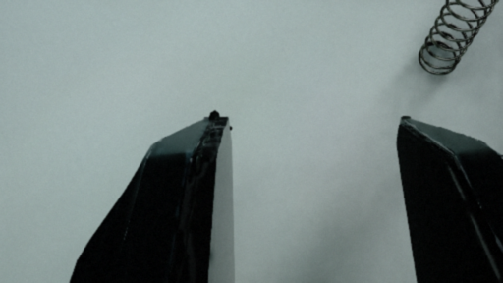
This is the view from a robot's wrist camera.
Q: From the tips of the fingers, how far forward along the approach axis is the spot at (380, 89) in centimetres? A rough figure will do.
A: 10 cm
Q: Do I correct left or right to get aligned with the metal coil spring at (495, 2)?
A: right
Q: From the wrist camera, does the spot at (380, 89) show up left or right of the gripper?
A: right
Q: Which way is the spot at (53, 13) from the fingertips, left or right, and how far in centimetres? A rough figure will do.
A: left: 10 cm
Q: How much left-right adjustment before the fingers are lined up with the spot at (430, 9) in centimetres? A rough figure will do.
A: right: 6 cm
